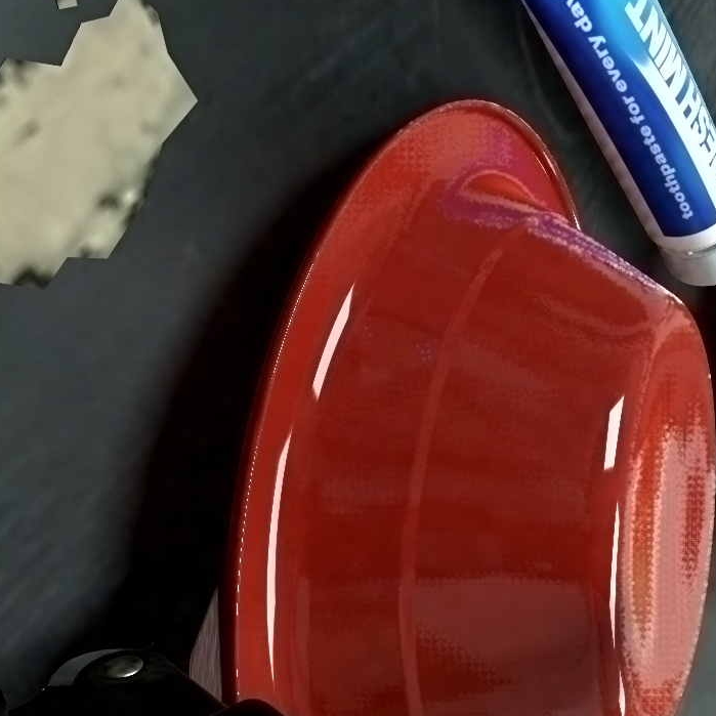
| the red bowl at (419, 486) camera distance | 16.3 centimetres |
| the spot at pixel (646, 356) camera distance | 17.7 centimetres |
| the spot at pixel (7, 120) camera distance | 13.6 centimetres |
